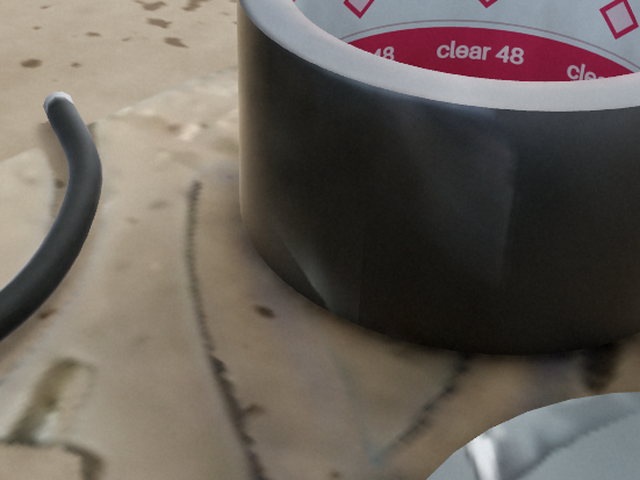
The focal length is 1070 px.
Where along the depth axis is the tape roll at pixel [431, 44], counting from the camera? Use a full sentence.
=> The photo places the tape roll at pixel [431, 44] at a depth of 25.0 cm.
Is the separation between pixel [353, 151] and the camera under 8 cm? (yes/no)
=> No.
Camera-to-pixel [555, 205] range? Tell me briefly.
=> Pixel [555, 205] sits 17.0 cm from the camera.
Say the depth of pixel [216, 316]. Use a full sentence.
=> Seen from the camera, pixel [216, 316] lies at a depth of 19.5 cm.
